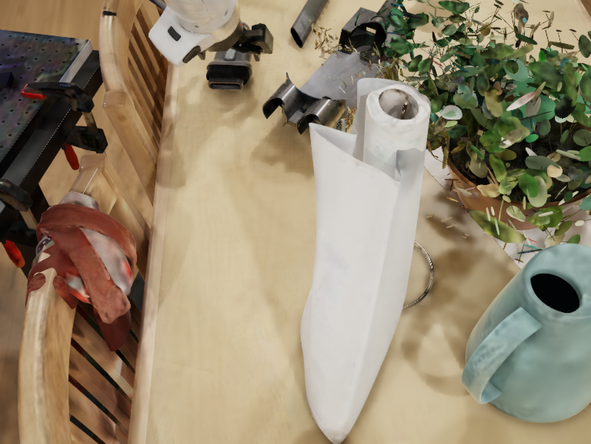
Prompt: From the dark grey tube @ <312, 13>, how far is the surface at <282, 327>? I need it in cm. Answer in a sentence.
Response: The straight-line distance between the dark grey tube @ <312, 13> and the surface at <282, 327> is 63.2 cm.

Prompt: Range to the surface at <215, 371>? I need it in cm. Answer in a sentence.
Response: From where the picture was taken, the surface at <215, 371> is about 76.6 cm away.

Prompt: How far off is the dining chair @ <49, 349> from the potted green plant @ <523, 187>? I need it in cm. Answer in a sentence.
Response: The potted green plant @ <523, 187> and the dining chair @ <49, 349> sit about 54.0 cm from each other.

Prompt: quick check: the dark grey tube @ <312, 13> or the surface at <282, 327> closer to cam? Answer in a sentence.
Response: Between the dark grey tube @ <312, 13> and the surface at <282, 327>, the one closer to the camera is the surface at <282, 327>.

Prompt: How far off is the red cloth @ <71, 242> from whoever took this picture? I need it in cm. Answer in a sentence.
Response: Looking through the camera, the red cloth @ <71, 242> is about 74.7 cm away.

